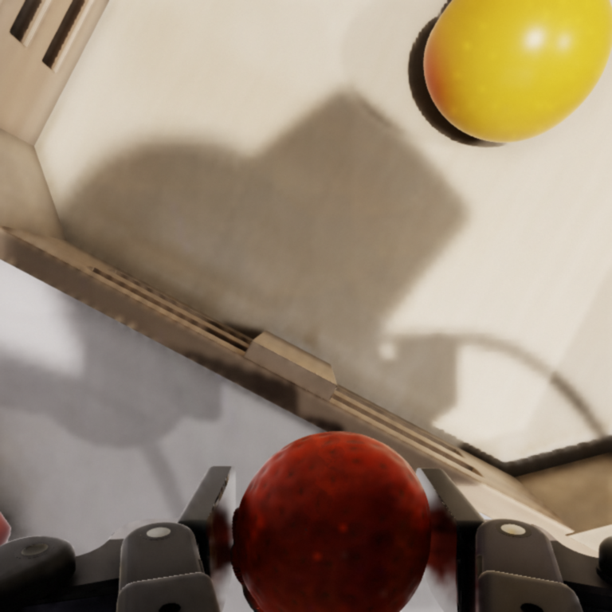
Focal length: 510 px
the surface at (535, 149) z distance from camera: 203 mm
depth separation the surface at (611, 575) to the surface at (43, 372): 131 mm
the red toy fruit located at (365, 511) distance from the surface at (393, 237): 129 mm
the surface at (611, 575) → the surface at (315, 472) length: 52 mm
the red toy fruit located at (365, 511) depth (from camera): 95 mm
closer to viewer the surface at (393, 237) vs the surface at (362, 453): the surface at (362, 453)
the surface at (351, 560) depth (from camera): 95 mm
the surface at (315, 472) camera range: 102 mm
